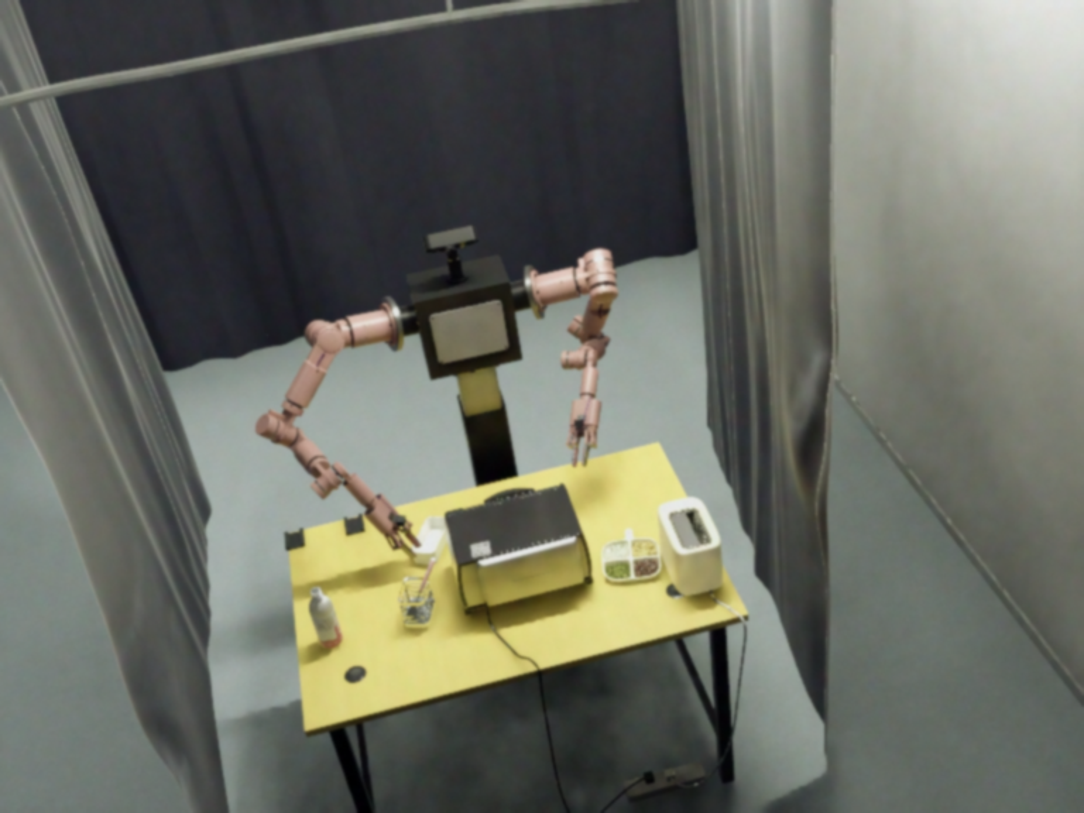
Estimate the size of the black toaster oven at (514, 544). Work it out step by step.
Real size ≈ 36.0 cm
Endpoints: (451, 561), (581, 528)
Size in the image = √((581 - 451)² + (561 - 528)²) = 134 px
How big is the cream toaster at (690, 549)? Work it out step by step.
Real size ≈ 26.4 cm
Endpoints: (680, 499), (700, 592)
Size in the image = √((700 - 680)² + (592 - 499)²) = 95 px
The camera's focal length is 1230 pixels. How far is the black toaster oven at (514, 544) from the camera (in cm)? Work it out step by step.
Depth = focal length × real size / size in the image = 1230 × 36.0 / 134 = 330.4 cm
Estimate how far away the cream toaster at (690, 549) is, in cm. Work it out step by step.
Depth = focal length × real size / size in the image = 1230 × 26.4 / 95 = 341.8 cm
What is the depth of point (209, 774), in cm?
368.7
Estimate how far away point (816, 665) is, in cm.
376.5
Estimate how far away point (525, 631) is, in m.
3.313
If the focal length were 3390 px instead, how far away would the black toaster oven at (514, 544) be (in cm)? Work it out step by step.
Depth = focal length × real size / size in the image = 3390 × 36.0 / 134 = 910.7 cm
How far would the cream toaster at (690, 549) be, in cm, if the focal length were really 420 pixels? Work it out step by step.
Depth = focal length × real size / size in the image = 420 × 26.4 / 95 = 116.7 cm
